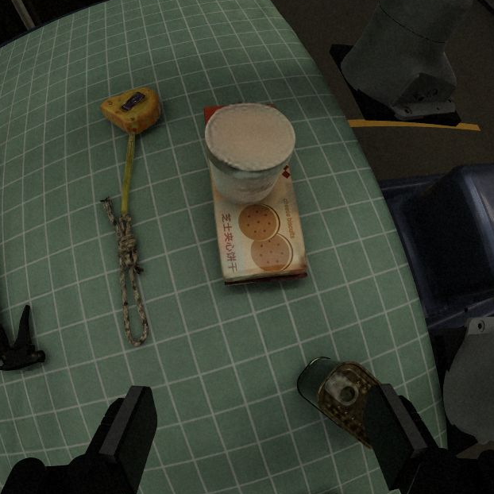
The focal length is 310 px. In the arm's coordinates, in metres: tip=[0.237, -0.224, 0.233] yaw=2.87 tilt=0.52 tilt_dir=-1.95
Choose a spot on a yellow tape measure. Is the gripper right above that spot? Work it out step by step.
Yellow tape measure: pixel (140, 112)
Where the gripper would land: (240, 360)
Gap right in the image ~ -0.133 m
Gap up in the image ~ 0.305 m
Image right, in the arm's axes = (cos(yaw), sin(yaw)) = (cos(2.87), sin(2.87)) = (-0.963, 0.268)
Image up, in the arm's axes = (-sin(yaw), cos(yaw)) = (-0.268, -0.963)
Move = gap right * image right + gap up * image up = -0.133 * (-0.963, 0.268) + 0.305 * (-0.268, -0.963) = (0.046, -0.329) m
New position = tip + move = (0.237, -0.224) + (0.046, -0.329) = (0.283, -0.553) m
Length of the move = sqrt(0.046**2 + (-0.329)**2) = 0.332 m
Lined up (within 0.02 m)? 0.332 >= 0.02, so no
